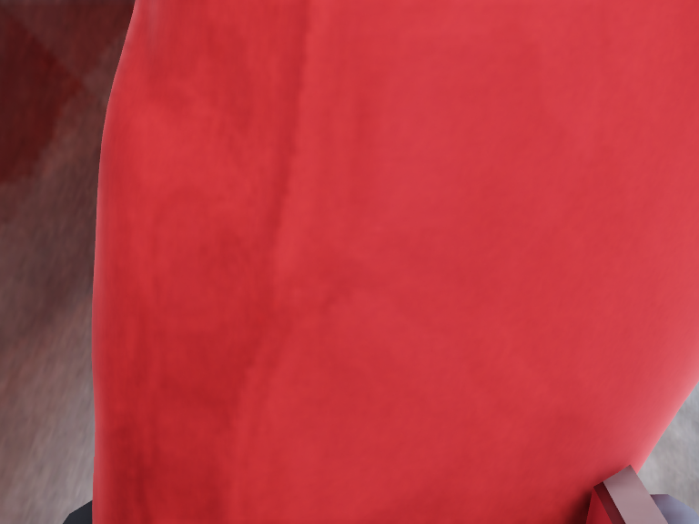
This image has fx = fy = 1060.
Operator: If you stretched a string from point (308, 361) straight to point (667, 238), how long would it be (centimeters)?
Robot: about 4.6 cm
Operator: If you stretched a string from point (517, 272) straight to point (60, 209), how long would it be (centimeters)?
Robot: about 11.7 cm
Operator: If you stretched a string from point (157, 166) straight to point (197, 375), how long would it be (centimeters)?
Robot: about 2.0 cm
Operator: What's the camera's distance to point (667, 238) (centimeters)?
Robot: about 12.1 cm
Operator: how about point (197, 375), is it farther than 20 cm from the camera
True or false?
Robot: false
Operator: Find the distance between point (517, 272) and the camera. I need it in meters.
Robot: about 0.109 m
